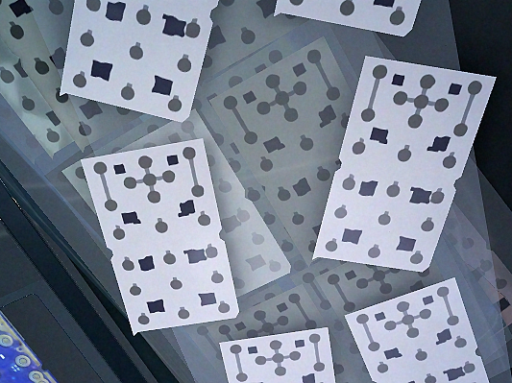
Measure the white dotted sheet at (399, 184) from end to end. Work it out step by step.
True size ≈ 7.6 cm
Edge pixels: (378, 265), (430, 66)
Size in pixels = √((430 − 378)² + (265 − 66)²) = 206 px
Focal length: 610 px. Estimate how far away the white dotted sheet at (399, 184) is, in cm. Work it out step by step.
Distance = focal length × true size ÷ size in pixels = 610 × 7.6 ÷ 206 = 22.5 cm
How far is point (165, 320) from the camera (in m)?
0.245
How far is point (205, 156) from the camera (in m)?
0.216
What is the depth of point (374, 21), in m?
0.196
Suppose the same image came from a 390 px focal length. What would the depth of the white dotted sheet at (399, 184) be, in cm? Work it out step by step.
Distance = focal length × true size ÷ size in pixels = 390 × 7.6 ÷ 206 = 14.4 cm
